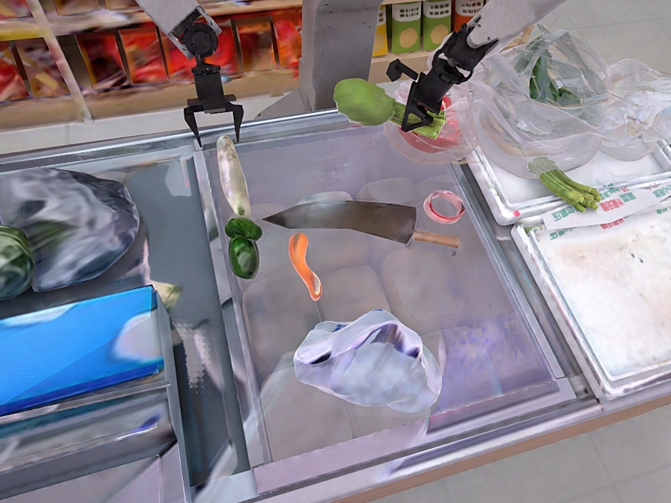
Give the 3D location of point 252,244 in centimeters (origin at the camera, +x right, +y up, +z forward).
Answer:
(-18.6, 1.5, 116.6)

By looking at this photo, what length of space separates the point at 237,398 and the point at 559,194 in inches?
37.46

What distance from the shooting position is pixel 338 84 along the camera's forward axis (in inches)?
44.98

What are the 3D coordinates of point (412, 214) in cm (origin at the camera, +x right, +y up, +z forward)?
(20.0, 9.7, 133.6)

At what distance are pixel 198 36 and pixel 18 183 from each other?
0.563 m

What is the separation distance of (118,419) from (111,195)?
55.8cm

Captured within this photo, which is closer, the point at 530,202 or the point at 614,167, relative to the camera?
the point at 530,202

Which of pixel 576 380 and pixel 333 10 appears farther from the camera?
pixel 333 10

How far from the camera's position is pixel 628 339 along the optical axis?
1.194 metres

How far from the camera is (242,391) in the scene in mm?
1077

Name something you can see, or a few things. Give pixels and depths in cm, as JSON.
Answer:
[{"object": "white bag", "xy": [367, 371], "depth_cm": 93.8}, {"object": "orange carrot", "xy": [296, 242], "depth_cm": 121.2}, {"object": "cleaver knife", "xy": [398, 217], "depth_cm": 132.8}, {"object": "clear plastic bag", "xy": [535, 129], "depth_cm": 126.0}]

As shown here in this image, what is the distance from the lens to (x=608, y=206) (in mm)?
1350

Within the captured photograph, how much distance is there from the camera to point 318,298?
3.819 feet

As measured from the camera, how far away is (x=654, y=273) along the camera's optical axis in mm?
1292

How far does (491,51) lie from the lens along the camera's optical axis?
3.377 ft

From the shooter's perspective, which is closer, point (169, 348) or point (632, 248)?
point (169, 348)

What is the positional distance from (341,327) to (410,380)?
0.189 m

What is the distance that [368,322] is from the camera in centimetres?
100.9
